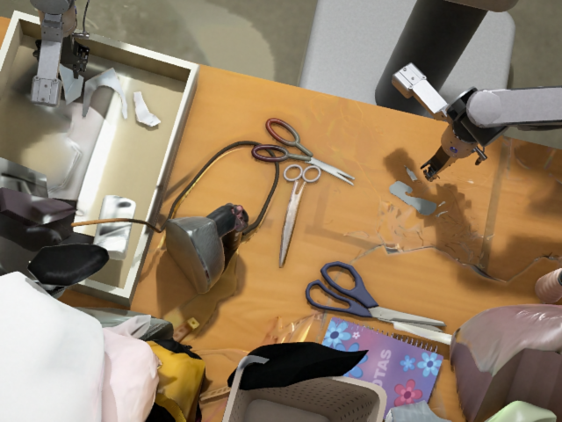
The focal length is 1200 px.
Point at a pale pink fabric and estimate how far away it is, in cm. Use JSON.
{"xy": [138, 388], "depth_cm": 181.9}
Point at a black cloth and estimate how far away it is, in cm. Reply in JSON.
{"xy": [296, 357], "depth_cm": 182.5}
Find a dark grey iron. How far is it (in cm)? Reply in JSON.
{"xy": [203, 258], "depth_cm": 189.3}
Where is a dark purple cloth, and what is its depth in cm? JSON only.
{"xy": [16, 207], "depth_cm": 192.8}
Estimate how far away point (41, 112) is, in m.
2.118
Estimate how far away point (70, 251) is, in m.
1.856
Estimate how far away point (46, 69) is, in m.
1.831
